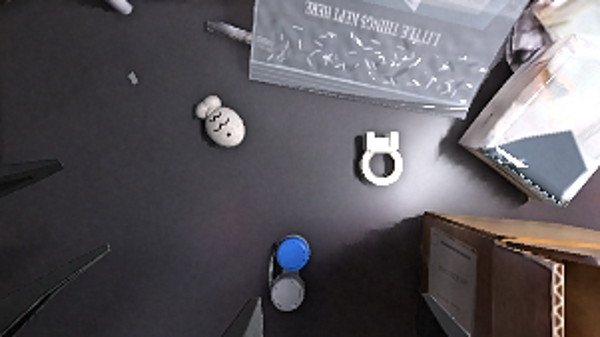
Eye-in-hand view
Operator: width check, the off-white ring at x=383, y=146 vs 7 centimetres: is it wider
True or false?
Robot: False
